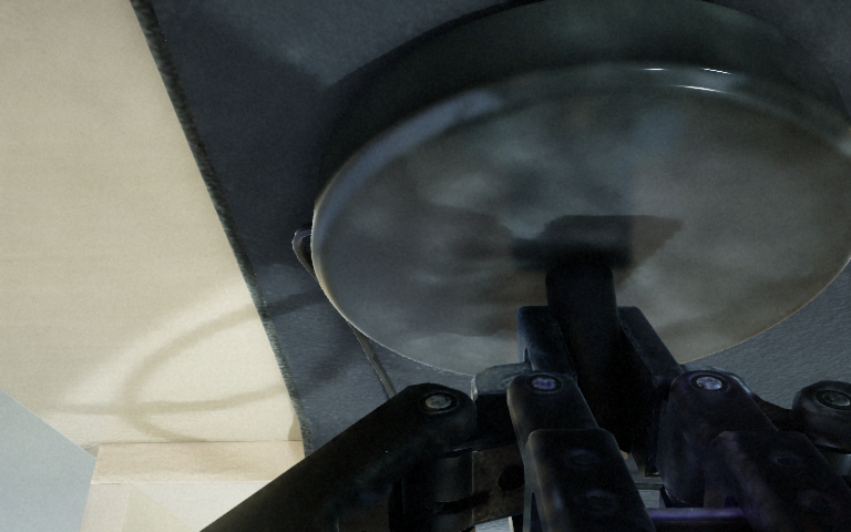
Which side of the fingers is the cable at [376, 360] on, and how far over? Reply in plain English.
About 5.3 centimetres left, I think.

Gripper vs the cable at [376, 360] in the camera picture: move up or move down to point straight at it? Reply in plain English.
Down from the camera's view.

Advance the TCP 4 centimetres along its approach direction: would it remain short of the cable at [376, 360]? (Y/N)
Y

